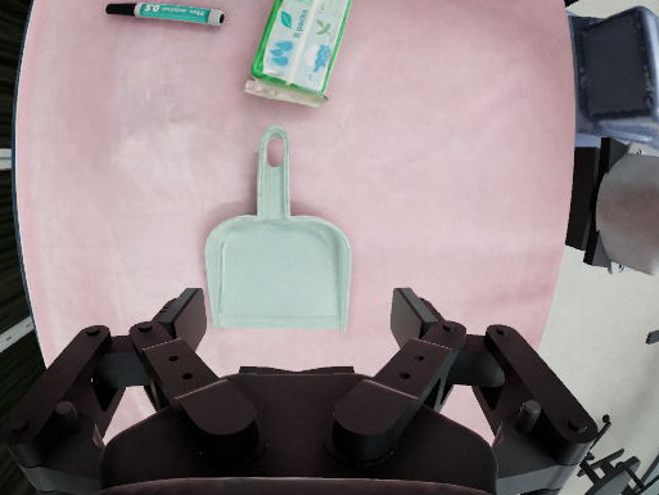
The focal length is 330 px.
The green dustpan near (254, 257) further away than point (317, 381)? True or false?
True.

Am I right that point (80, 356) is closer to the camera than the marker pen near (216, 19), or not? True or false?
True.

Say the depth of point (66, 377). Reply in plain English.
I'd estimate 6.3 centimeters.

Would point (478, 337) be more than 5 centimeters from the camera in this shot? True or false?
True.

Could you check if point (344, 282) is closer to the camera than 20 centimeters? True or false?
False.

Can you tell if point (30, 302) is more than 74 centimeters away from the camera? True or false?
False.

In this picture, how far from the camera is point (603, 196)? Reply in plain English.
Around 31.6 centimeters.

